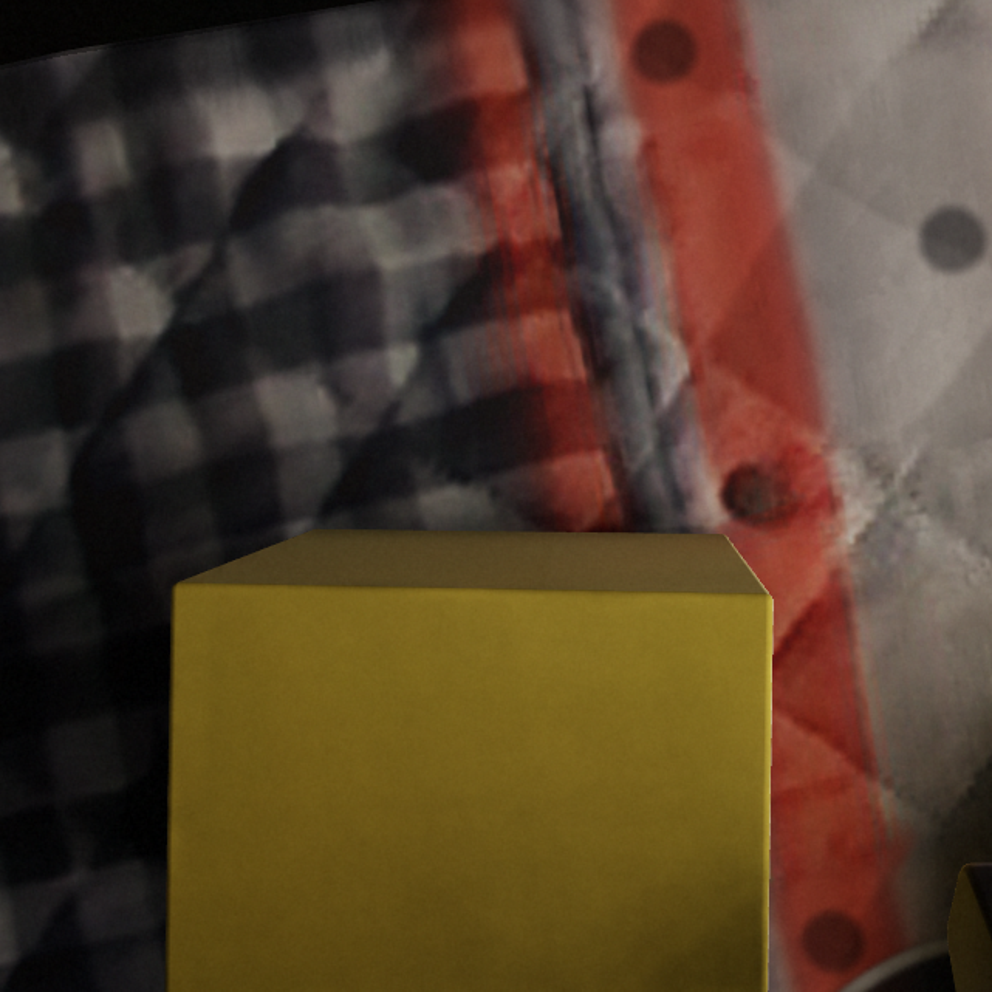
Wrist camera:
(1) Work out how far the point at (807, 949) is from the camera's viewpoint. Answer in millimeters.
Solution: 187 millimetres
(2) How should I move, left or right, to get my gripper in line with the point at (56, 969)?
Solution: Left
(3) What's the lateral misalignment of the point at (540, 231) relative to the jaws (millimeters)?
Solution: 4 millimetres right
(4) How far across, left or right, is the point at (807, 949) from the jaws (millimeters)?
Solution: 42 millimetres right
